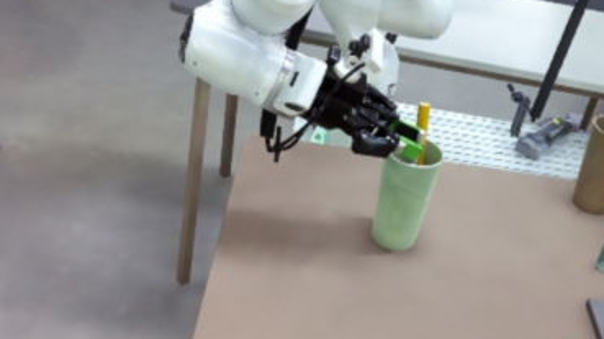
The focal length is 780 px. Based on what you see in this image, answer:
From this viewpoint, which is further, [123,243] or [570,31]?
[123,243]

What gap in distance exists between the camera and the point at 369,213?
125.2cm

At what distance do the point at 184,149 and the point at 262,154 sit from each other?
5.516 feet

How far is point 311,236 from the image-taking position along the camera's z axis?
3.879 ft

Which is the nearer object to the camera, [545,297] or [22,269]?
[545,297]

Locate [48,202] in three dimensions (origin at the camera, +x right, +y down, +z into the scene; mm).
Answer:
(-824, 104, 2619)

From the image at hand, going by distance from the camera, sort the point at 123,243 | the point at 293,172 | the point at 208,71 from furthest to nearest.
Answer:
1. the point at 123,243
2. the point at 293,172
3. the point at 208,71

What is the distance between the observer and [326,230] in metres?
1.201

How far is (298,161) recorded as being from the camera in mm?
1356

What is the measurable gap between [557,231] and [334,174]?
38.8cm

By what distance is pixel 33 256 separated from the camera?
2394mm

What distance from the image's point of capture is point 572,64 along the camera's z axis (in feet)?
6.463

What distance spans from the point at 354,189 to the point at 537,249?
12.40 inches

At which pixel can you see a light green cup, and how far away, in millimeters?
(408, 182), 1102 millimeters

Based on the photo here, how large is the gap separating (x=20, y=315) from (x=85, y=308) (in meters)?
0.167

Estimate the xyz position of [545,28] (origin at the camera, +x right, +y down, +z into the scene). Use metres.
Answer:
(0.701, -0.404, 2.174)

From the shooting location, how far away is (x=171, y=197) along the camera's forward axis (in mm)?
2730

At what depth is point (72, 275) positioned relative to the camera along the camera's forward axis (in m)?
2.345
